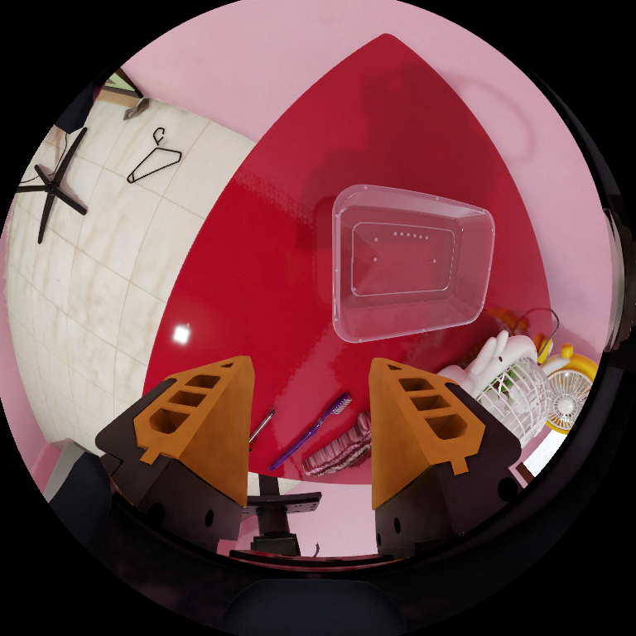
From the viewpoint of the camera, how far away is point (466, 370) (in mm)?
256

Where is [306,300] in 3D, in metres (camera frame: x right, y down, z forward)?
(-0.010, -0.015, 0.195)

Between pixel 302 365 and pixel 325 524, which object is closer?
pixel 302 365

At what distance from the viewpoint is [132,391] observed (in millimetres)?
945

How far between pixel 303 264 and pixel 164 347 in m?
0.154

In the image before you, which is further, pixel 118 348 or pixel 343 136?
pixel 118 348

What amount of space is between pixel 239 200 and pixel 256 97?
501 millimetres

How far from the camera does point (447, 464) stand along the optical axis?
0.109ft

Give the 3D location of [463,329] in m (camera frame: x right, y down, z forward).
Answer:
(0.193, 0.015, 0.257)

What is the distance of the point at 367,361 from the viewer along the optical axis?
0.238m

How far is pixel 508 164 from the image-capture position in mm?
179

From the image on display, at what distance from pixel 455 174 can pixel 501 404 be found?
1.143 ft

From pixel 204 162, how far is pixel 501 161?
0.909 meters

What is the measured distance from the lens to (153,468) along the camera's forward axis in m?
0.029

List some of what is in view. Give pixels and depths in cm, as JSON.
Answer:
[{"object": "purple toothbrush", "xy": [343, 400], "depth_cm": 24.2}, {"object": "striped cloth", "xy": [354, 454], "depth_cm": 27.7}, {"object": "clear plastic container", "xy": [394, 272], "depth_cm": 19.9}]

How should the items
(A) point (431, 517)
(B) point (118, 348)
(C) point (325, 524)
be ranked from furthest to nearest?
(C) point (325, 524) → (B) point (118, 348) → (A) point (431, 517)

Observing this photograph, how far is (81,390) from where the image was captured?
0.849 m

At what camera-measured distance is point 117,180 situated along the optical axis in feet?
1.811
